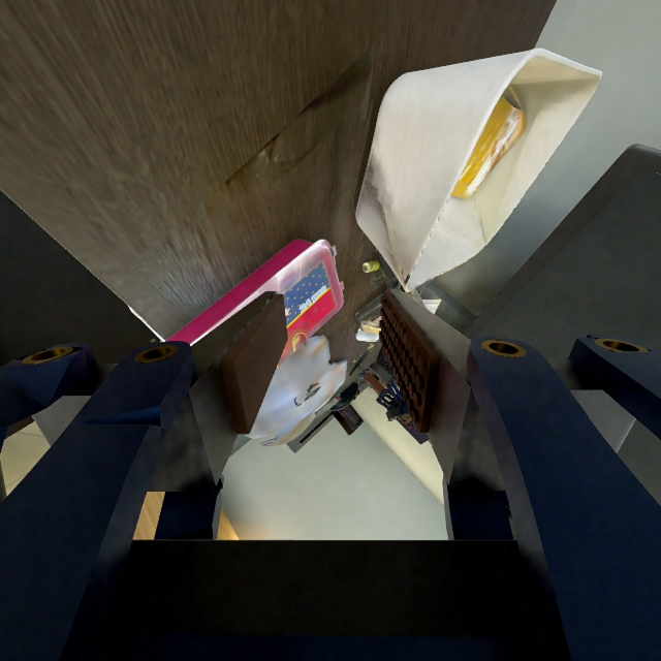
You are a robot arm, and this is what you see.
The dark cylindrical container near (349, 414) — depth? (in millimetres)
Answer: Around 876 mm
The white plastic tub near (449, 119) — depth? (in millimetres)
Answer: Around 137 mm
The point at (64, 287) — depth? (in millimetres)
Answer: Around 450 mm
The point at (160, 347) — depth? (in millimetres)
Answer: Around 43 mm
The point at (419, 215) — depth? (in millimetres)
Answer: Around 174 mm
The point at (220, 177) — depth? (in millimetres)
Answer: Around 145 mm
